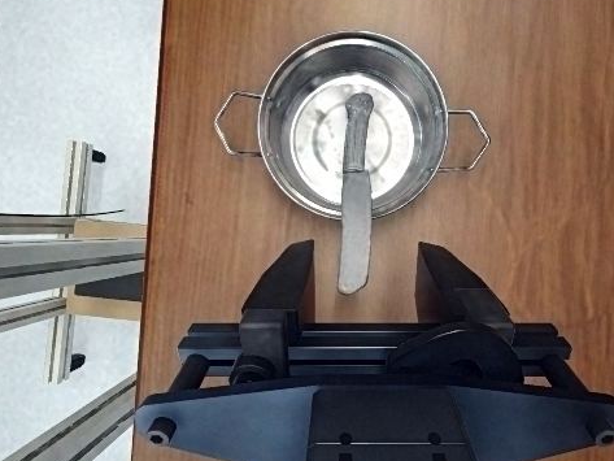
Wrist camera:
From the camera, how far is the surface at (229, 391) in cm? A rough figure will do. Tell me briefly.
7 centimetres, roughly.
The grey knife at (358, 218) is how far from the camera in cm? A rough figure will do. Tell me briefly.
Around 17 centimetres.
Which sits in front relative to the camera, the silver pot at (310, 85) or the surface at (16, 262)? Tell me briefly.
The silver pot at (310, 85) sits closer.
Is the surface at (365, 62) or is the surface at (66, 370) the farther one from the camera? Tell me briefly.
The surface at (66, 370), by depth.
For this image, determine the depth of the surface at (207, 83). (in cm) A rough figure will do. Tell me briefly.
Estimated at 22 centimetres.
How far does the surface at (225, 174) lie from the point of view of this shot in cm? A rough figure will do. Tell me briefly.
About 22 centimetres from the camera.
